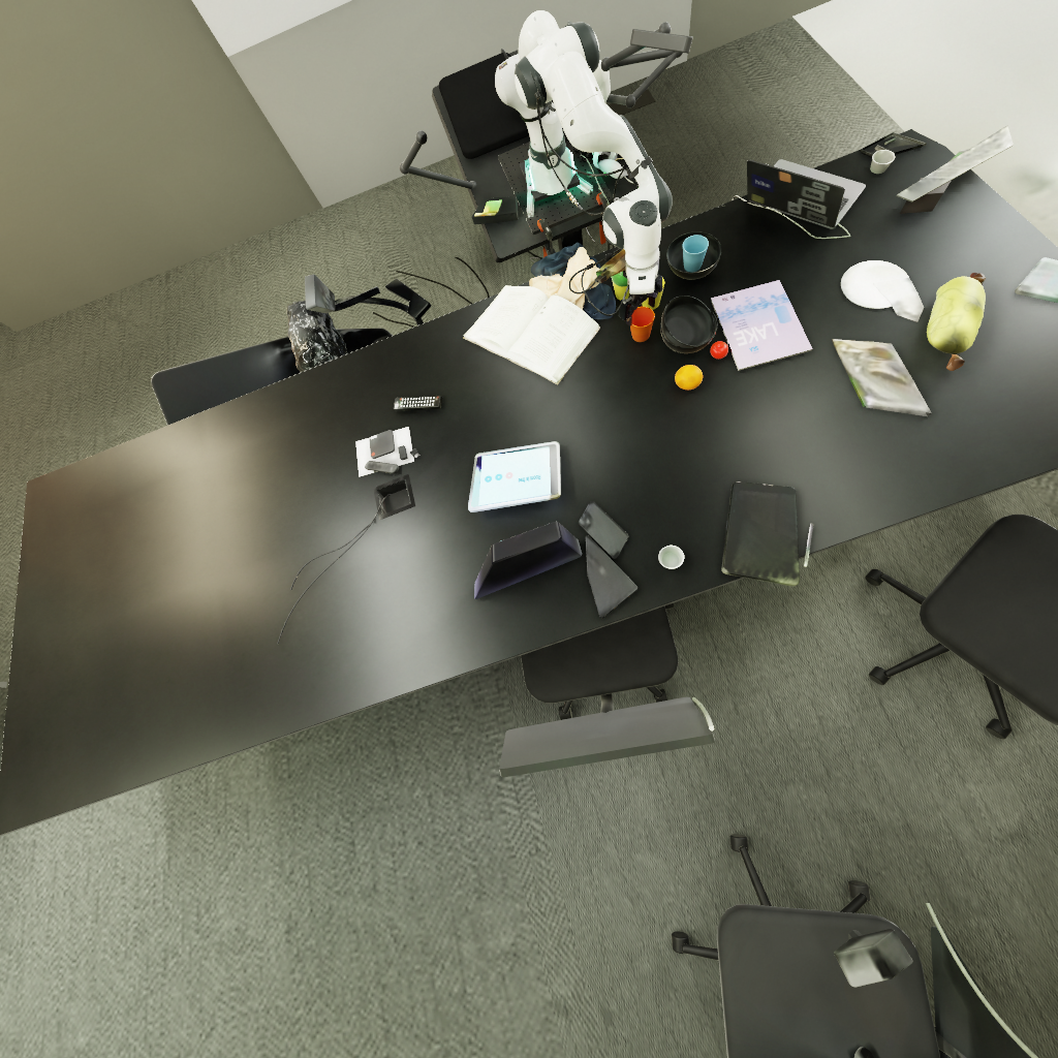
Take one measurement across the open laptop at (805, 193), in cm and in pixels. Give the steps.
Real size ≈ 35.7 cm
Endpoints: (747, 176), (851, 207)
Apparent size = √((851 − 747)² + (207 − 176)²) = 109 px
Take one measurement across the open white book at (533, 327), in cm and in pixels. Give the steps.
Real size ≈ 24.9 cm
Endpoints: (516, 363), (548, 298)
Apparent size = √((548 − 516)² + (363 − 298)²) = 72 px
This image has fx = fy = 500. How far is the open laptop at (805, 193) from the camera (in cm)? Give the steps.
Distance from the camera = focal length × real size ÷ apparent size = 500 × 35.7 ÷ 109 = 163.8 cm
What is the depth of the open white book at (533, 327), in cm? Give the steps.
Distance from the camera = focal length × real size ÷ apparent size = 500 × 24.9 ÷ 72 = 172.9 cm
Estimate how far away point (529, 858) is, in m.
1.82
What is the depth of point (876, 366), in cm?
138.7
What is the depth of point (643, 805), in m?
1.81
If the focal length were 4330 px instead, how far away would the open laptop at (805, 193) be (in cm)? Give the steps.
Distance from the camera = focal length × real size ÷ apparent size = 4330 × 35.7 ÷ 109 = 1418.2 cm
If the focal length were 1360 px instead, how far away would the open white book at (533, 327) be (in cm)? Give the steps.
Distance from the camera = focal length × real size ÷ apparent size = 1360 × 24.9 ÷ 72 = 470.3 cm
